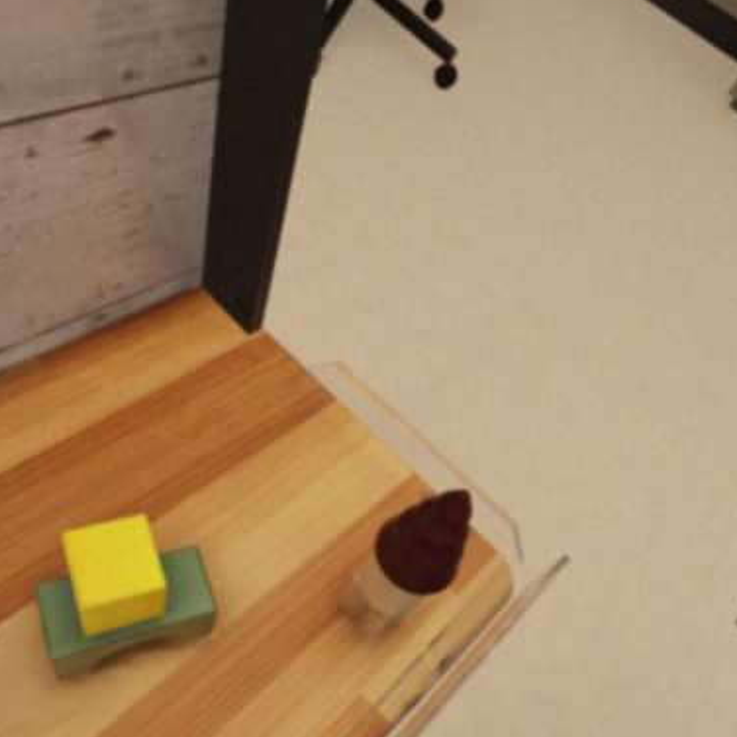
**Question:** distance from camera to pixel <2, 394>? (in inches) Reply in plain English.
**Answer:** It's roughly 12.4 inches from the lens.

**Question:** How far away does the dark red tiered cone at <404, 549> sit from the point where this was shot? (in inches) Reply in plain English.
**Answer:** It's roughly 9.0 inches from the lens.

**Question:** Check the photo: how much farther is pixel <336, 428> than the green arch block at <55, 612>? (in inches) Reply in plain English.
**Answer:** About 5.0 inches further away.

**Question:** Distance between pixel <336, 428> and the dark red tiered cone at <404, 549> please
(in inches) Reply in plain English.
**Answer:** Around 5.3 inches.

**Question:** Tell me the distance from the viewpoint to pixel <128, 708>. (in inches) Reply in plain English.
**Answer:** About 9.4 inches from the camera.

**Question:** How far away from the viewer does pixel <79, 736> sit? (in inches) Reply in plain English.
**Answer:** Pixel <79, 736> sits about 9.0 inches away.

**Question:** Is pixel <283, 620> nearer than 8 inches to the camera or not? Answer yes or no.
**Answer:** No.

